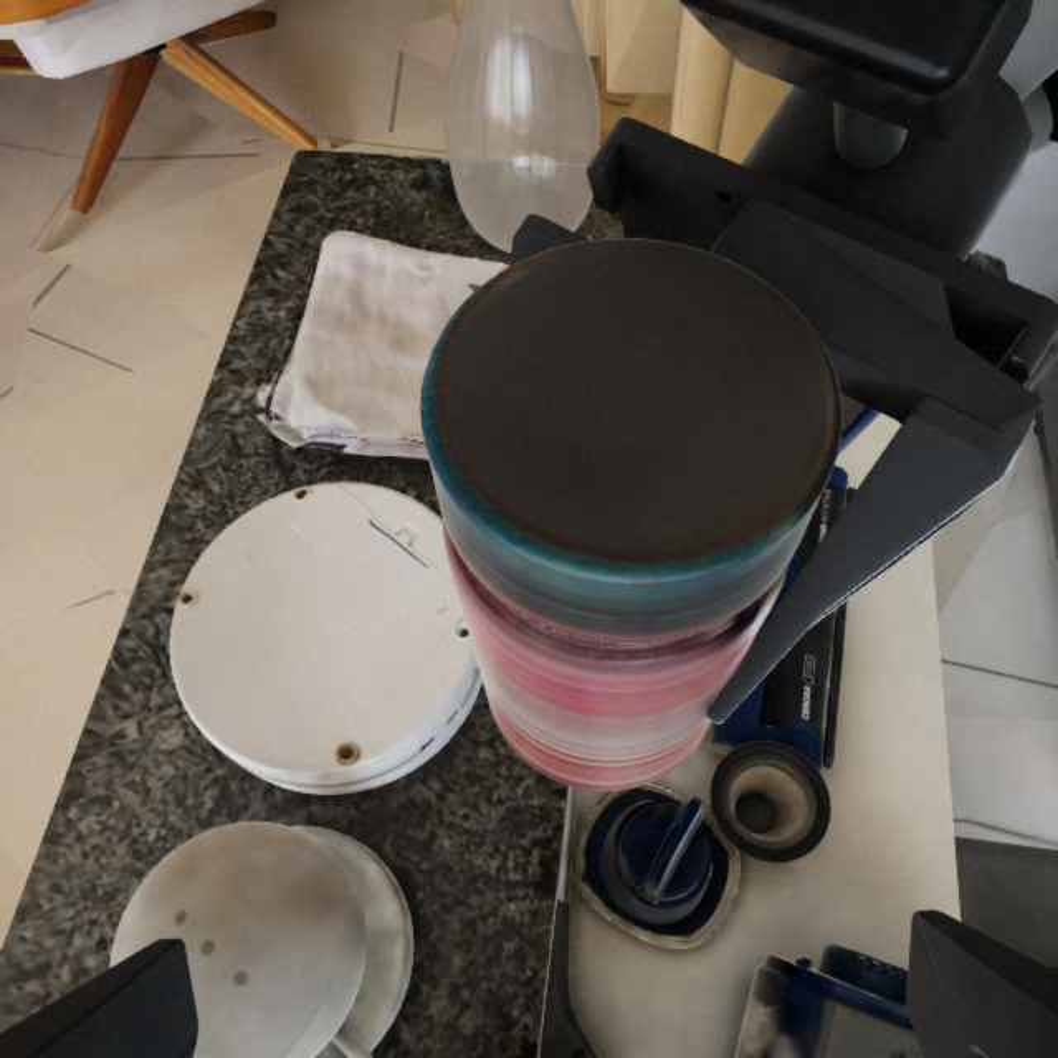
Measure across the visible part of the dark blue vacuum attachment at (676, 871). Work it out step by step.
Real size ≈ 10.1 cm
Edges: (583, 825), (733, 900)
Apparent size = √((733 - 583)² + (900 - 825)²) = 168 px
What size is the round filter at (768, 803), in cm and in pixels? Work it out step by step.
Real size ≈ 7.0 cm
Edges: (730, 842), (810, 762)
Apparent size = √((810 - 730)² + (842 - 762)²) = 113 px
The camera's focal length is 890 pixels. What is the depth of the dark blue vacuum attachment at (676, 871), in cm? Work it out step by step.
Distance = focal length · real size / apparent size = 890 · 10.1 / 168 = 53.5 cm
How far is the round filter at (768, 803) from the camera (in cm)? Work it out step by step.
Distance = focal length · real size / apparent size = 890 · 7.0 / 113 = 55.1 cm
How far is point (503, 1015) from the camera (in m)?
0.40
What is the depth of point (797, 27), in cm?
11.4
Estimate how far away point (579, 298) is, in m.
0.14
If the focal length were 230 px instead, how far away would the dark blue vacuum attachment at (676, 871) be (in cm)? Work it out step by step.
Distance = focal length · real size / apparent size = 230 · 10.1 / 168 = 13.8 cm
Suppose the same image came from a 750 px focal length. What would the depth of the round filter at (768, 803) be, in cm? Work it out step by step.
Distance = focal length · real size / apparent size = 750 · 7.0 / 113 = 46.5 cm
